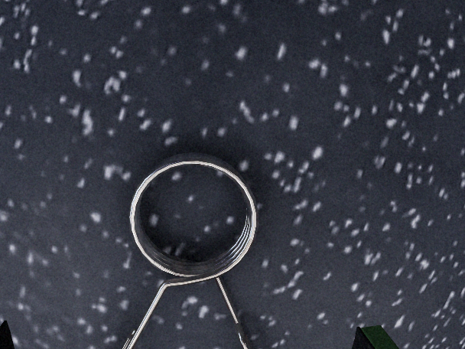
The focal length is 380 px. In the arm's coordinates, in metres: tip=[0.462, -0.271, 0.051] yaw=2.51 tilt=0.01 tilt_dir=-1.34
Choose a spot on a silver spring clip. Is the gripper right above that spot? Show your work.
Silver spring clip: at (244, 244)
Going straight down, the gripper lands at: (181, 228)
Gap right in the image ≈ 0.028 m
Gap up in the image ≈ -0.001 m
Image right, in the arm's axes = (cos(yaw), sin(yaw)) = (cos(2.51), sin(2.51)) = (-0.807, 0.590)
Image up, in the arm's axes = (-sin(yaw), cos(yaw)) = (-0.590, -0.807)
Move = gap right · image right + gap up · image up = 0.028 · (-0.807, 0.590) + (-0.001) · (-0.590, -0.807) = (-0.022, 0.017) m
New position = tip + move = (0.462, -0.271) + (-0.022, 0.017) = (0.440, -0.254) m
Distance to move = √((-0.022)² + 0.017²) = 0.028 m
Lined up (within 0.02 m)? 0.028 ≥ 0.02, so no
